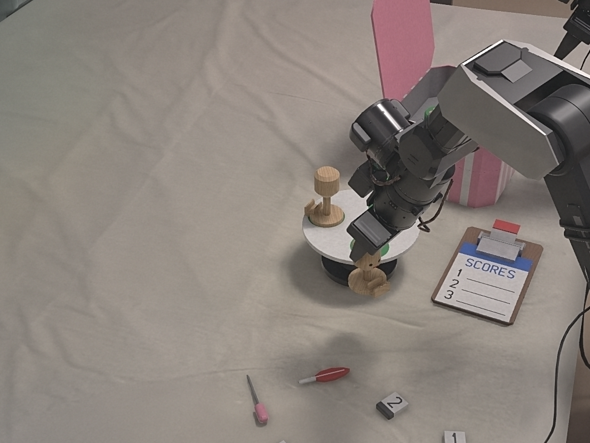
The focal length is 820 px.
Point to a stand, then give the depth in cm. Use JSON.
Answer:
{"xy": [323, 178], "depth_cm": 120.6}

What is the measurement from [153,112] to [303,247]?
0.539 metres

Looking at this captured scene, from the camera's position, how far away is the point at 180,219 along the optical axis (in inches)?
55.31

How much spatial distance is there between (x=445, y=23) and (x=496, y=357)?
1.100 m

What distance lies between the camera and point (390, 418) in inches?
41.75

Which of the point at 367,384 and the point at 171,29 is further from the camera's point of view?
the point at 171,29

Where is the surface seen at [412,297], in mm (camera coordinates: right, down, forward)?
(179, 115, 1242)

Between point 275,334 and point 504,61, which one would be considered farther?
point 275,334

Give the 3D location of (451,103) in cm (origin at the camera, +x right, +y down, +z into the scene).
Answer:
(14.2, -10.8, 74.5)

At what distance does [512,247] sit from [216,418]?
550 millimetres

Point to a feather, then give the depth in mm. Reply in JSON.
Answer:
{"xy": [325, 374], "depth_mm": 1115}

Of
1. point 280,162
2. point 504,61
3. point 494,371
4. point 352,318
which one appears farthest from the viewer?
point 280,162

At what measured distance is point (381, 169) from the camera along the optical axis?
994mm

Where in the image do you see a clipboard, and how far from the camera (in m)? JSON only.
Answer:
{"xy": [505, 238], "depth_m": 1.310}

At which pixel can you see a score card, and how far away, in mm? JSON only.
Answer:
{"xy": [494, 282], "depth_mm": 1250}

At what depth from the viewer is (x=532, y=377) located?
1.113 m

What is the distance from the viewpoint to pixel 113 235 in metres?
1.375

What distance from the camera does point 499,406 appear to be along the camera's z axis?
3.527 feet

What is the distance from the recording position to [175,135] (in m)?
1.618

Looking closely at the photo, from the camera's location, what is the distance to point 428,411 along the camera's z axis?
1.072 m

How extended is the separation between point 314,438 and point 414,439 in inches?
5.01

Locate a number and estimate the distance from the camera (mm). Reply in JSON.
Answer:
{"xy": [392, 401], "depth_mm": 1075}
